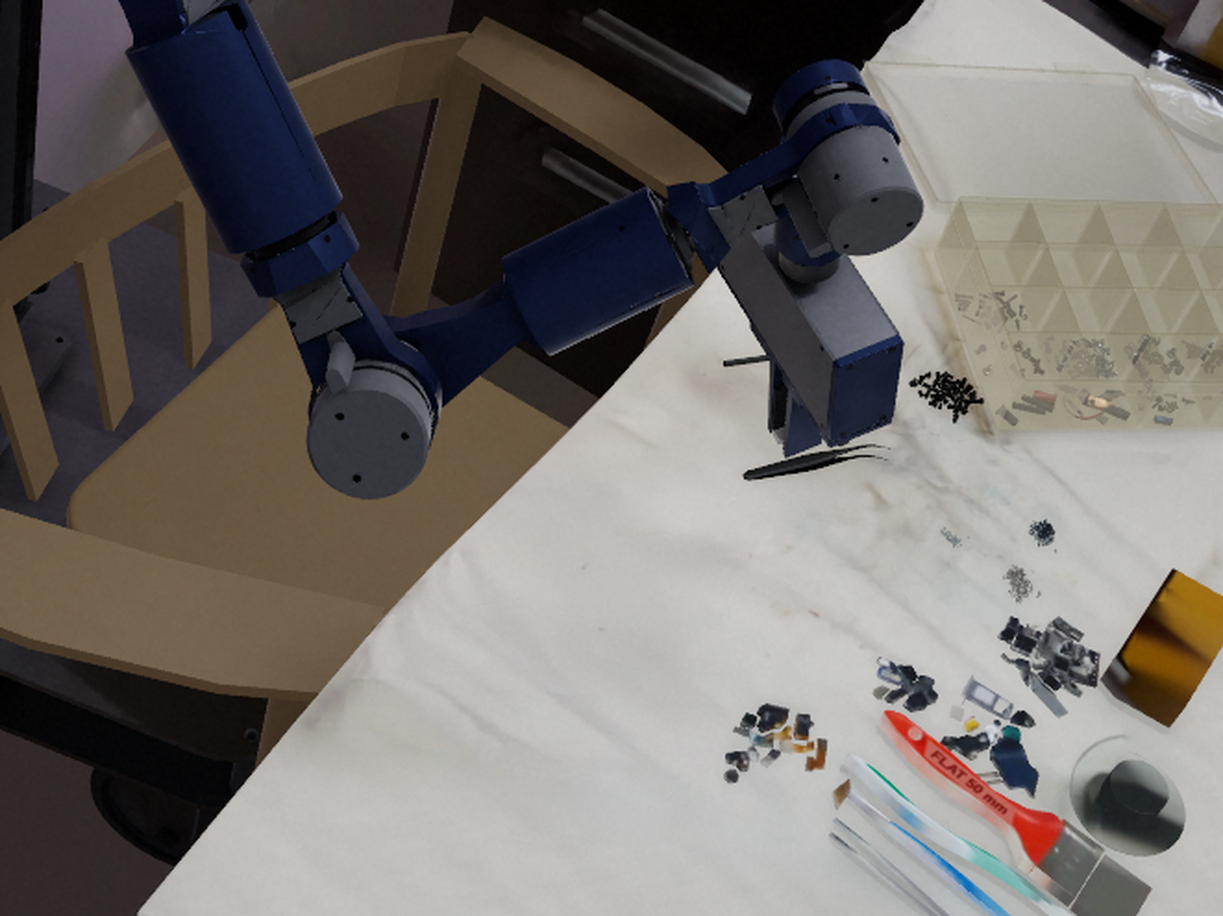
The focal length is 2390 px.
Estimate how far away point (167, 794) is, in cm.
202.2
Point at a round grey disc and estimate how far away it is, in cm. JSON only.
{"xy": [1109, 781], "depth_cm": 156.8}
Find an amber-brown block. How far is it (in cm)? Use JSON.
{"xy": [1170, 652], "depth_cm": 163.4}
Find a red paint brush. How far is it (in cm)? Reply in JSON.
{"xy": [1057, 865], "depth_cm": 152.6}
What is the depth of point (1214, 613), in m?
1.67
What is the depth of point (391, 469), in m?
1.23
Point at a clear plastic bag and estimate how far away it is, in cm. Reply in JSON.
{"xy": [1177, 89], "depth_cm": 200.6}
